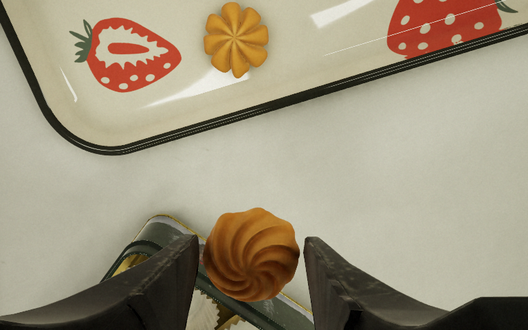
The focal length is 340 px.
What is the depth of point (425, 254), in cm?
27.1
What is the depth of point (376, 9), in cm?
22.1
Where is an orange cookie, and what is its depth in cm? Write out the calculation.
Pixel: (247, 258)
Opposite edges: (210, 234), (293, 276)
Size in the image = √((293 - 210)² + (276 - 234)²) = 93 px
Physical size ≈ 4.0 cm
Depth = focal length × physical size / size in the image = 340 × 4.0 / 93 = 14.6 cm
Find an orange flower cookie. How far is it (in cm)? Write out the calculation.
Pixel: (237, 27)
Opposite edges: (208, 54), (259, 24)
Size in the image = √((259 - 208)² + (54 - 24)²) = 59 px
Physical size ≈ 3.8 cm
Depth = focal length × physical size / size in the image = 340 × 3.8 / 59 = 21.9 cm
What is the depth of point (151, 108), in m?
0.235
